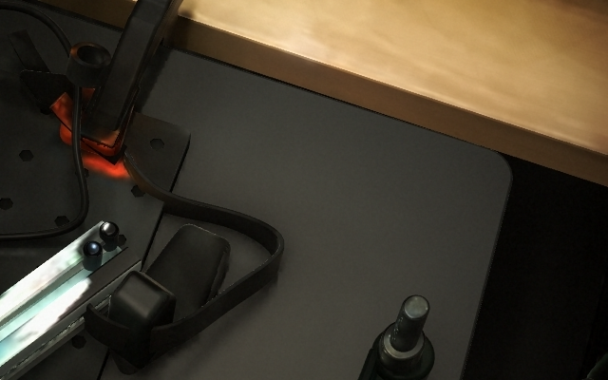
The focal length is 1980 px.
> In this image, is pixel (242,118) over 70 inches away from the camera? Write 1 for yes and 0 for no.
0
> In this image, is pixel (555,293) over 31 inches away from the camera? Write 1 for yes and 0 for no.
1
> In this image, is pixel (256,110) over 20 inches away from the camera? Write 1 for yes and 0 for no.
1
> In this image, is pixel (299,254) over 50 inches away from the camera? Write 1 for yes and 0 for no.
0
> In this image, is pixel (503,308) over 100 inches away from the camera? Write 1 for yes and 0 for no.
0
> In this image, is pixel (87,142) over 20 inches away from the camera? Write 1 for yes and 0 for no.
1
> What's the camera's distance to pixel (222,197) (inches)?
34.2
